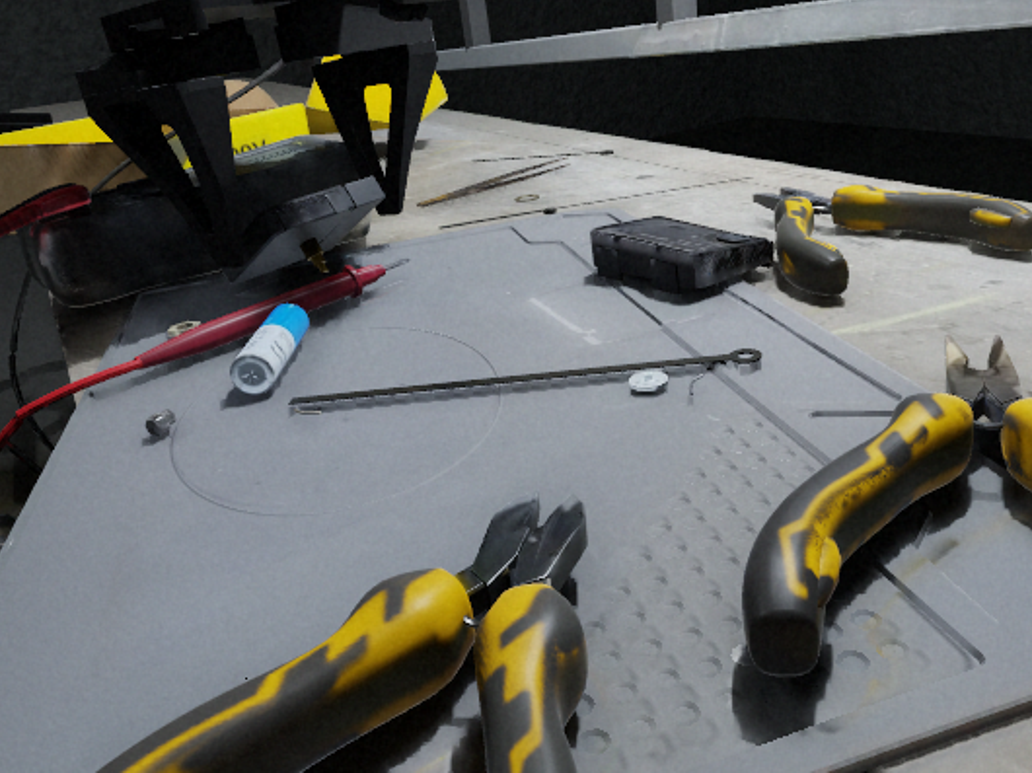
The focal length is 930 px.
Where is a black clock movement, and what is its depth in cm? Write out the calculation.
Position in the image: (645, 242)
Endpoints: (590, 238), (745, 271)
Span in the image = √((745 - 590)² + (271 - 238)²) = 158 px
Actual span ≈ 6.2 cm
Depth = focal length × actual span / span in the image = 930 × 6.2 / 158 = 36.5 cm
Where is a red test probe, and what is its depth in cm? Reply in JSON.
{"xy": [201, 335], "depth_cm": 32.6}
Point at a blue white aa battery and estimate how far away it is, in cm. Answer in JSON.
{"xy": [263, 347], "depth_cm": 29.2}
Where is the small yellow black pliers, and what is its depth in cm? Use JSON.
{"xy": [995, 220], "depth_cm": 34.5}
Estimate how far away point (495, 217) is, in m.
0.49
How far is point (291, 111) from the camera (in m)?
0.58
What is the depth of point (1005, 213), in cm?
34.4
